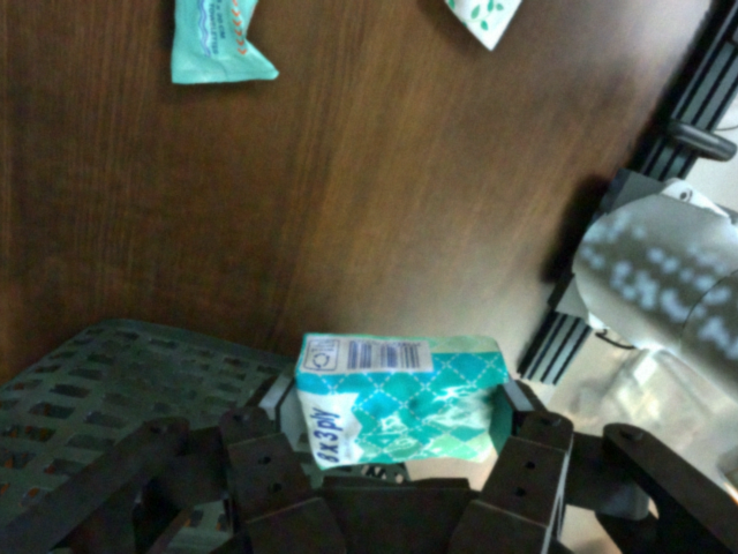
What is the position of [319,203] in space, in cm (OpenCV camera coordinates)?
(-5.0, -7.7, 42.1)

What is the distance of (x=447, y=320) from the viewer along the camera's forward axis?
495 mm

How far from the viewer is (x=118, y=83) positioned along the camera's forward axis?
0.363 meters

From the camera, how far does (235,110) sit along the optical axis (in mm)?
378

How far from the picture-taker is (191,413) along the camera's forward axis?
343 mm

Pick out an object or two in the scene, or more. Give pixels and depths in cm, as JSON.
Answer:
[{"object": "teal packet", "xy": [198, 55], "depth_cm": 32.8}]

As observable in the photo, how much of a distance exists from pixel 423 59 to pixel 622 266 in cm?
27.7

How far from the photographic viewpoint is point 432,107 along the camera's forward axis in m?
0.388

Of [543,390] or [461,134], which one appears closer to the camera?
[461,134]

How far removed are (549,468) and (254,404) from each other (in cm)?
8.7

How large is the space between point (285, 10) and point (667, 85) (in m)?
0.387

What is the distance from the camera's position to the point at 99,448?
0.501 metres

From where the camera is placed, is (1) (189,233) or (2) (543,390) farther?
(2) (543,390)

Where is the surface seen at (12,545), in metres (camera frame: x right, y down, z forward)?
(-0.057, 0.043, 0.069)

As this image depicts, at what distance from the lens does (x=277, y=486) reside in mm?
74

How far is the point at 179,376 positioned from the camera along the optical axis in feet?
1.530

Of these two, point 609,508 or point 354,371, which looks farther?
point 354,371

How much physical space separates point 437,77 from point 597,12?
0.535 ft
